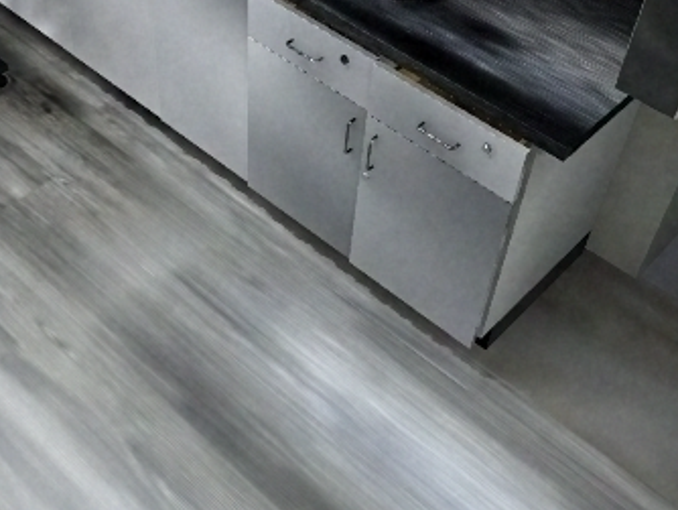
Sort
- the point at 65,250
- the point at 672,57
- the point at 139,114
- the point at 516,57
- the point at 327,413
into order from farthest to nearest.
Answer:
the point at 139,114, the point at 65,250, the point at 327,413, the point at 516,57, the point at 672,57

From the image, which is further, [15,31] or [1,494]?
[15,31]

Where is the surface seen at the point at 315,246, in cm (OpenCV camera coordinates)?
(-7.1, -2.5, 289.5)

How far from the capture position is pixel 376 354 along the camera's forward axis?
265.0 cm

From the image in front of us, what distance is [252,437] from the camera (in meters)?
2.45

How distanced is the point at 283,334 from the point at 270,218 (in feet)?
1.46

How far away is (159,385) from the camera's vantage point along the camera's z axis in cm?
253.4

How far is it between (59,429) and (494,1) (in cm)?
151.7

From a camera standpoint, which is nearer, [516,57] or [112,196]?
[516,57]

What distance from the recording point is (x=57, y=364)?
2.55 m

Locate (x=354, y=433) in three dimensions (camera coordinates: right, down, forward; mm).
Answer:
(39, 458, 2481)

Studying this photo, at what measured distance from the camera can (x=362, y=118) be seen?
2347 millimetres

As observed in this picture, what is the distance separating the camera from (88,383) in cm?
252.2

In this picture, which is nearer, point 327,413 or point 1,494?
point 1,494

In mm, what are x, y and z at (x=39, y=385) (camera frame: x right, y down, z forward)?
(-783, 339, 2507)

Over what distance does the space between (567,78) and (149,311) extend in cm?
130.8

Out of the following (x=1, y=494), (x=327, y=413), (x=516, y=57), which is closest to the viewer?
(x=516, y=57)

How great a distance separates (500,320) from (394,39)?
86.6 centimetres

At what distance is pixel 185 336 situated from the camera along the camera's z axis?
2.64 metres

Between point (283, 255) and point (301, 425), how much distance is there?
58.4 centimetres

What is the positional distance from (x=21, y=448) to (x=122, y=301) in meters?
0.50

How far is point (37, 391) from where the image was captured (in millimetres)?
2494

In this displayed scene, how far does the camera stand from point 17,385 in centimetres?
250.2
